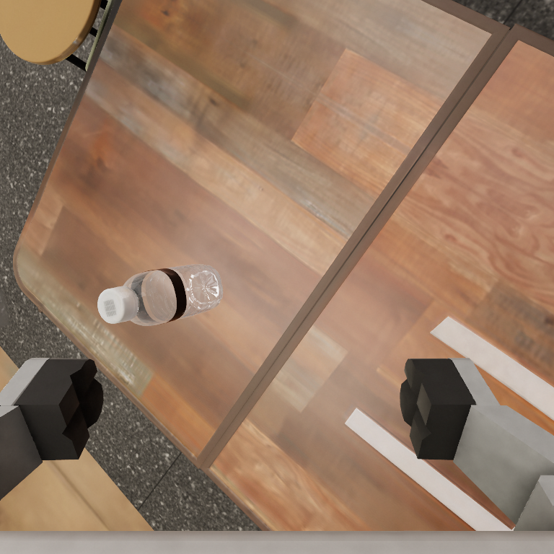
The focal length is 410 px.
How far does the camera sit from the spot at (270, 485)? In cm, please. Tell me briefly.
The depth is 50.4 cm.

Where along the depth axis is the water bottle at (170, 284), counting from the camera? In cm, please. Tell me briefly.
Somewhere near 41.2 cm.

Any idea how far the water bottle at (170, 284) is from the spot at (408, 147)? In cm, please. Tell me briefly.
Straight line: 27.5 cm.

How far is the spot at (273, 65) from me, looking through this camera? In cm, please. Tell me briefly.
I'd say 45.5 cm.

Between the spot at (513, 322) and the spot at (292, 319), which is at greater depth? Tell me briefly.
Looks like the spot at (292, 319).

